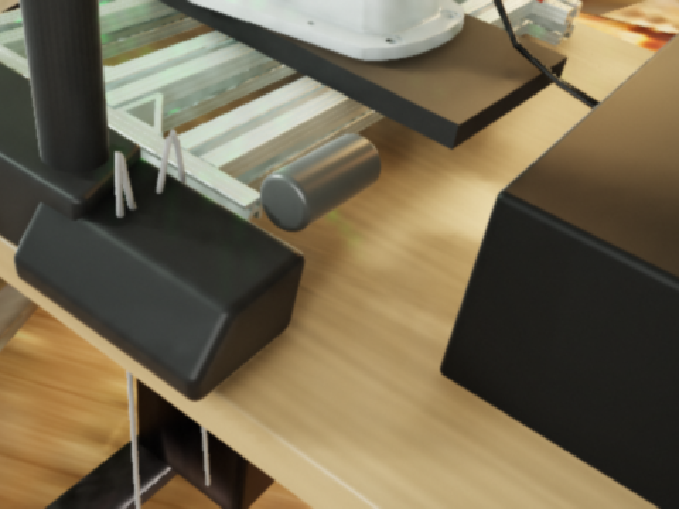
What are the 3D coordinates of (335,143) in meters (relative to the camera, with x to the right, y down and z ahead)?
(-0.002, -0.062, 0.432)

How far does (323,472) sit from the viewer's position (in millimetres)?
331

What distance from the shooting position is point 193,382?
333mm

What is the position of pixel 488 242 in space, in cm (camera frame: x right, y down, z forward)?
(6.4, -0.5, 32.6)

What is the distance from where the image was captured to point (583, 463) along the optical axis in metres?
0.35

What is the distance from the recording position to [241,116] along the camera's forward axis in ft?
1.56

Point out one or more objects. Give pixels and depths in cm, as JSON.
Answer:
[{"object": "small black box", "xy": [177, 324], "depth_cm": 33.8}]

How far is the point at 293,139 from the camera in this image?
48.1cm

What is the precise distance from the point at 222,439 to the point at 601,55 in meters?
0.55

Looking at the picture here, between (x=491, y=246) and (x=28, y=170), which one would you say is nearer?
(x=491, y=246)

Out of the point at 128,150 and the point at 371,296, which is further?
the point at 371,296

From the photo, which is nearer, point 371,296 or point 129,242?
point 129,242

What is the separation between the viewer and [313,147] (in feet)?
1.66

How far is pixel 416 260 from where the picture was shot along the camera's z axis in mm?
448

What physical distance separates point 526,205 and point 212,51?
32.4 cm

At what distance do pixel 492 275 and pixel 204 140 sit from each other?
0.20m

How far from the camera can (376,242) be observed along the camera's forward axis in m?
0.46

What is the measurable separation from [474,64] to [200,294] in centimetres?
30.3
